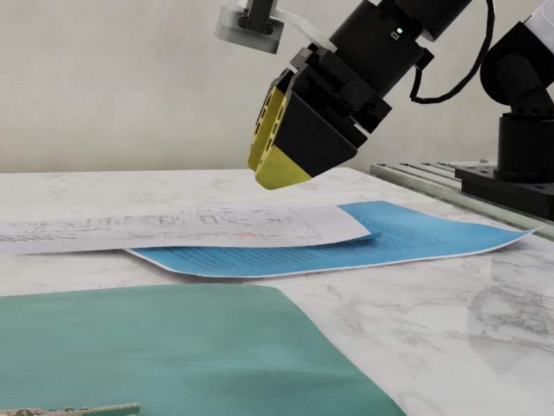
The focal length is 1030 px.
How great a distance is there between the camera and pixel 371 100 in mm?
686

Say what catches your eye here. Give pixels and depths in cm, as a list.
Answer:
- blue paper sheet [405, 226]: 82.3 cm
- white printed paper [158, 232]: 78.4 cm

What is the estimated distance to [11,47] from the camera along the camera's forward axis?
45.65 inches

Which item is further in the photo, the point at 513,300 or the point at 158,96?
the point at 158,96

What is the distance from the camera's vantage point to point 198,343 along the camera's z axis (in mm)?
500

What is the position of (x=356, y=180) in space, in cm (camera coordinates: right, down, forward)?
(8.7, -3.0, 112.8)

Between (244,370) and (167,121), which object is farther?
(167,121)

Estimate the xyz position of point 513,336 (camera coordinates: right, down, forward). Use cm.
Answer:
(12.3, 6.7, 53.8)

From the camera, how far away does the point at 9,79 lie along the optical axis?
1165 mm

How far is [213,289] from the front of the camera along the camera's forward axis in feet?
1.959

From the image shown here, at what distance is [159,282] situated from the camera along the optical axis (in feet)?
2.094

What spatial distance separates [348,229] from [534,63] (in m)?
0.275

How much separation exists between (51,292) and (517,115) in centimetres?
54.3

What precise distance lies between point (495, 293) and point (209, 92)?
26.19 inches

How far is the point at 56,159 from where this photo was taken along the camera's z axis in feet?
3.916

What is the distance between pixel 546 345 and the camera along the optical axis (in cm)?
52.4

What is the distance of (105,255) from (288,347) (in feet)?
0.834

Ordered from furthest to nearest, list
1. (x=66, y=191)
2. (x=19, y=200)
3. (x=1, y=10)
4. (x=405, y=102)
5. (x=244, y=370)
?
(x=405, y=102), (x=1, y=10), (x=66, y=191), (x=19, y=200), (x=244, y=370)
